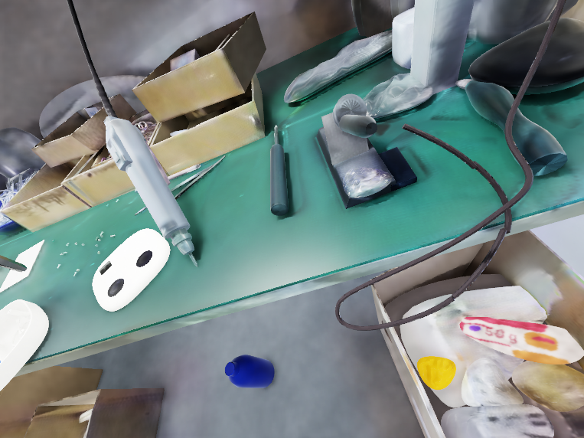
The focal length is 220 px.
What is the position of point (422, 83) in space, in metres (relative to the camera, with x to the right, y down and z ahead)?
(0.185, -0.192, 0.314)

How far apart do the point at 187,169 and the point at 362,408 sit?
2.870ft

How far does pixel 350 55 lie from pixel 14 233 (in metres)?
0.867

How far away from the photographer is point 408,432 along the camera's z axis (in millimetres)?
653

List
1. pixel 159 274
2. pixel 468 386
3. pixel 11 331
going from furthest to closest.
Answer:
1. pixel 468 386
2. pixel 11 331
3. pixel 159 274

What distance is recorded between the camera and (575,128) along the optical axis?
0.219m

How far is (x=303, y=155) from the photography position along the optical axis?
339mm

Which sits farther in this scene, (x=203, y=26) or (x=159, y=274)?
(x=203, y=26)

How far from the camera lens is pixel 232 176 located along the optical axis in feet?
1.212

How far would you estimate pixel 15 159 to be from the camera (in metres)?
0.584

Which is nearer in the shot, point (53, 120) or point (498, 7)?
point (498, 7)

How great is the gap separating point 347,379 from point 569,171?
0.833 meters

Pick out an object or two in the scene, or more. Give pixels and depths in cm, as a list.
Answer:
- cardboard bin [226,61]: 36.1 cm
- grey electric screwdriver [152,190]: 27.0 cm
- white housing cover [138,271]: 29.0 cm
- whitish wrapper [476,382]: 40.3 cm
- yellowish-brown oval packet [541,380]: 38.4 cm
- dark cable [511,143]: 17.8 cm

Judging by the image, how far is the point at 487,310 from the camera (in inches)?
18.46

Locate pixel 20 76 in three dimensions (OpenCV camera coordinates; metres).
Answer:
(-0.695, -0.365, 0.566)

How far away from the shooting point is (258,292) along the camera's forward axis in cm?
22.8

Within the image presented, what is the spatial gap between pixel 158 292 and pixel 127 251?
0.326 ft

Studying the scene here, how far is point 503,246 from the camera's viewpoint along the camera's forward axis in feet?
1.616
